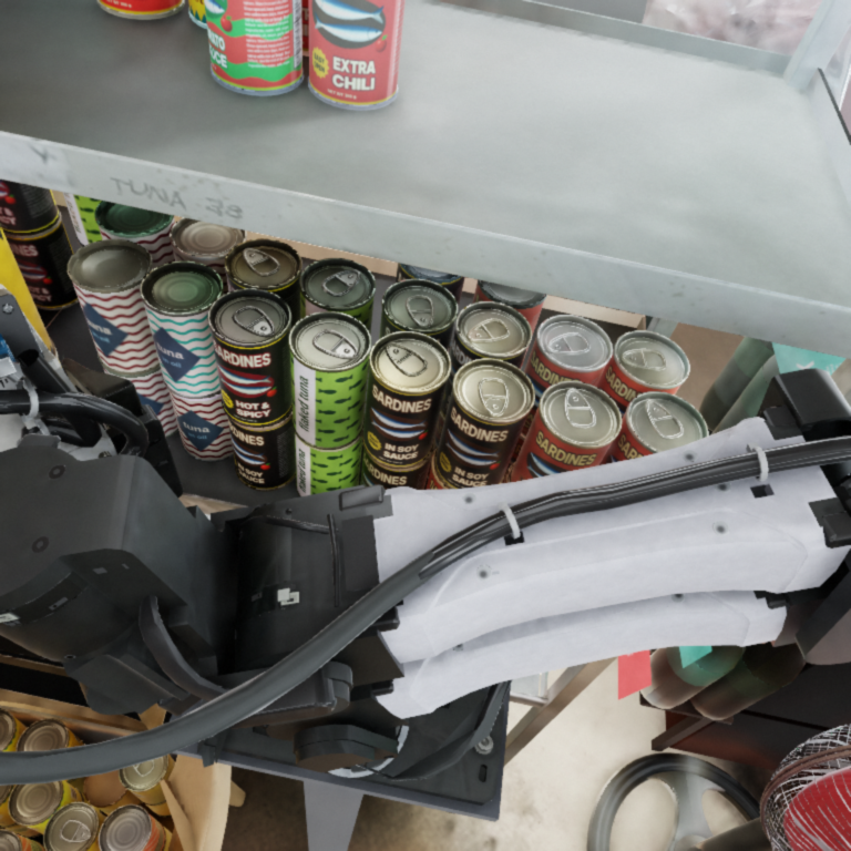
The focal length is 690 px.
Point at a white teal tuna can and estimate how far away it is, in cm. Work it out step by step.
Position in the image: (188, 361)
Opposite edges: (181, 261), (181, 397)
Span in pixels = 397 - 261 = 136 px
Actual span ≈ 10.0 cm
Distance = focal length × actual span / span in pixels = 690 × 10.0 / 136 = 50.7 cm
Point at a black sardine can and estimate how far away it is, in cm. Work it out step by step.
Position in the image: (496, 412)
Opposite edges: (445, 416), (520, 435)
Span in pixels = √((520 - 445)² + (435 - 416)²) = 77 px
Actual span ≈ 5.1 cm
Distance = focal length × actual span / span in pixels = 690 × 5.1 / 77 = 45.7 cm
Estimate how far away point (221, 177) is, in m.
0.308
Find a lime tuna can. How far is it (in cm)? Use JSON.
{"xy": [334, 382], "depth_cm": 44.1}
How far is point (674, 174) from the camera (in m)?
0.399
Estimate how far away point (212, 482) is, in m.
0.571
